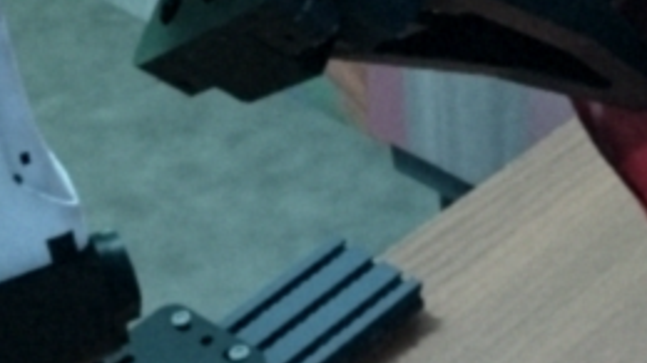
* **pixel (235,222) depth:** 216.7 cm
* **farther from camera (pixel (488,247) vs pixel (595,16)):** Pixel (488,247)
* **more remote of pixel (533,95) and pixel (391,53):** Pixel (533,95)
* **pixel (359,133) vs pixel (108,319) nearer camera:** Pixel (108,319)
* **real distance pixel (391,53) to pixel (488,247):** 56.2 cm
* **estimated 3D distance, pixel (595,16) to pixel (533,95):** 102.8 cm
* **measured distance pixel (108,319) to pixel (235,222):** 149.4 cm
